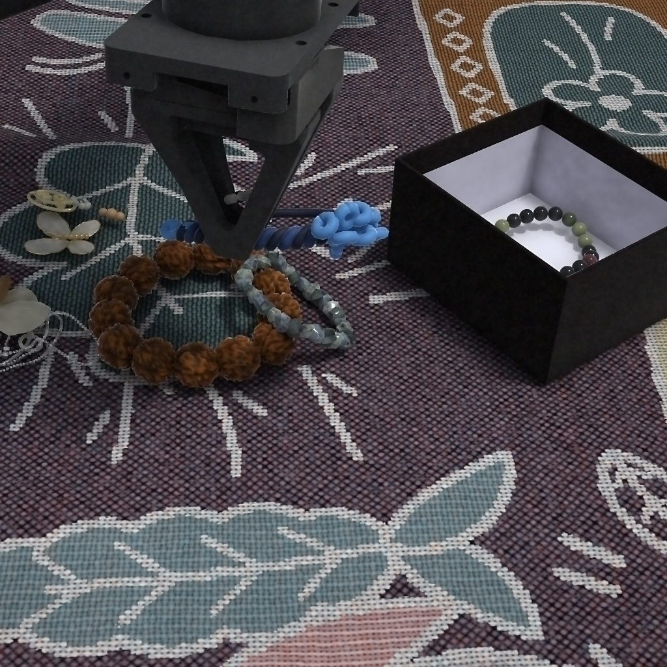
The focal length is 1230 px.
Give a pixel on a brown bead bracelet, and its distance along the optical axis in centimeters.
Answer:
(154, 355), 53.6 centimeters

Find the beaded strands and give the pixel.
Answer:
(36, 340)

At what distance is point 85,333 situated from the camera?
0.573 metres

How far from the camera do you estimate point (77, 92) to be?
0.736 metres

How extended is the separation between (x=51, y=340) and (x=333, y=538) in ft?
0.568

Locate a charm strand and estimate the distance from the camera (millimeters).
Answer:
[81,204], 630 millimeters

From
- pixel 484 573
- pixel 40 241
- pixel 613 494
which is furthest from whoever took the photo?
pixel 40 241

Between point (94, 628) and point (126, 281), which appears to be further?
point (126, 281)

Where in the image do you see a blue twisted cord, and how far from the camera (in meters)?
[347,221], 0.479 meters

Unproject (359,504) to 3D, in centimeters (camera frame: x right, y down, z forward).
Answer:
(1.1, 7.0, 50.0)

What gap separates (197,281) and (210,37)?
203 millimetres

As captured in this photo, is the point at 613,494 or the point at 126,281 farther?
the point at 126,281

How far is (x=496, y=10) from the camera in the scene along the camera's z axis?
33.02 inches

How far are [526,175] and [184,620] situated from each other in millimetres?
320

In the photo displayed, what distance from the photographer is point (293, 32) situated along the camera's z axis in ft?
1.393

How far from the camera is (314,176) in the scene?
26.73 inches

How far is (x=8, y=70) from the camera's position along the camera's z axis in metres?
0.751

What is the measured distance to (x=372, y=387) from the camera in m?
0.553

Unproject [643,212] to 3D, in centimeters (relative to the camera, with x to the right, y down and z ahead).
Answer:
(15.3, -6.0, 60.5)

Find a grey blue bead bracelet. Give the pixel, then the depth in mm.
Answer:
[243, 275], 571 mm

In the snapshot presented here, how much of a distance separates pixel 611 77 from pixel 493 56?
0.076 m

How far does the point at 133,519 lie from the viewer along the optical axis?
0.488 metres
